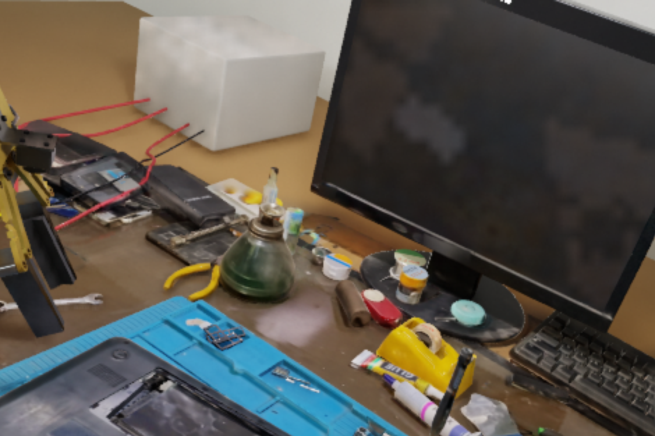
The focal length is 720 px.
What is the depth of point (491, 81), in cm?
76.9
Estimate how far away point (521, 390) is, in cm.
80.4
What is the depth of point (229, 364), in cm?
70.8
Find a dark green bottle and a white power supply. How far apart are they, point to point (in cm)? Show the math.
Dark green bottle: at (269, 273), depth ≈ 79.7 cm
White power supply: at (276, 89), depth ≈ 117.6 cm
Gap across the image ≈ 31.0 cm
Depth gap = 117.6 - 79.7 = 37.9 cm
Distance = √(gap across the image² + depth gap²) = √(31.0² + 37.9²) = 49.0 cm
